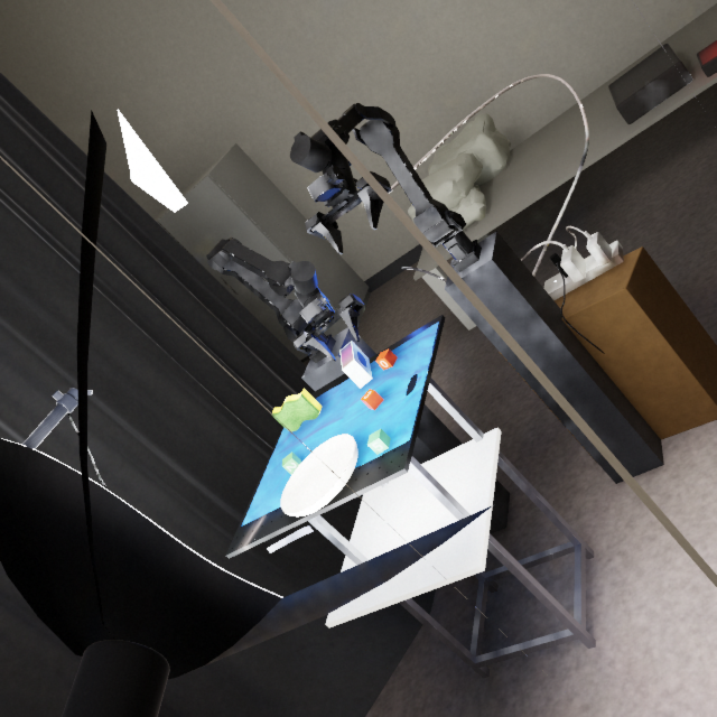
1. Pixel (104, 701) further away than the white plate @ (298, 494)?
No.
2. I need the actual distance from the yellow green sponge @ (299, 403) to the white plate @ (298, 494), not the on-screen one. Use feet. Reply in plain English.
I'd say 0.9 ft.
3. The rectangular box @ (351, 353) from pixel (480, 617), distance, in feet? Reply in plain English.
Straight line: 2.6 ft.
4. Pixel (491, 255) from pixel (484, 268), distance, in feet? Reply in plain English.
Roughly 0.1 ft in a straight line.
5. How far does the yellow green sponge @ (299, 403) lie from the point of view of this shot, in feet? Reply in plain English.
Depth: 6.0 ft.
